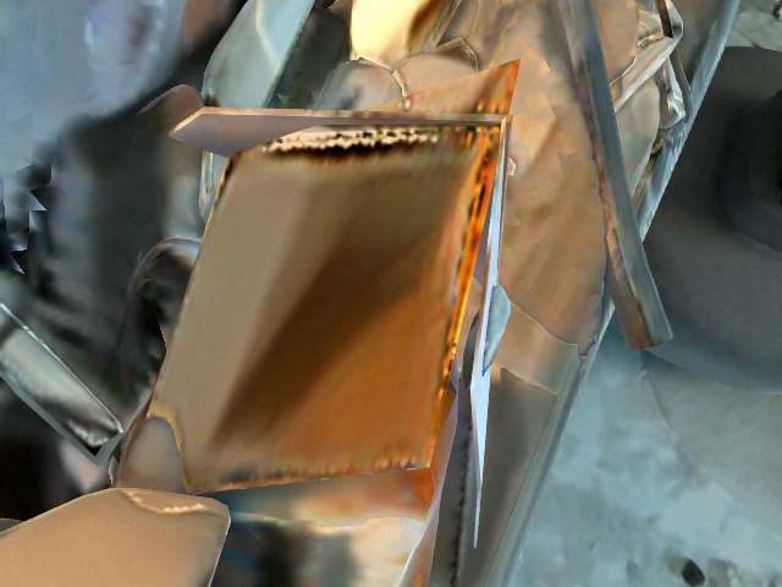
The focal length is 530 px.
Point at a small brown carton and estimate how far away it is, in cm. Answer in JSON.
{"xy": [296, 321], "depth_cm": 16.1}
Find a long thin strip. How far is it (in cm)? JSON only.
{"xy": [646, 318], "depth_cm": 22.7}
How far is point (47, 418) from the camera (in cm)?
19.2
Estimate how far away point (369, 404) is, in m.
0.16
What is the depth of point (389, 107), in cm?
15.0
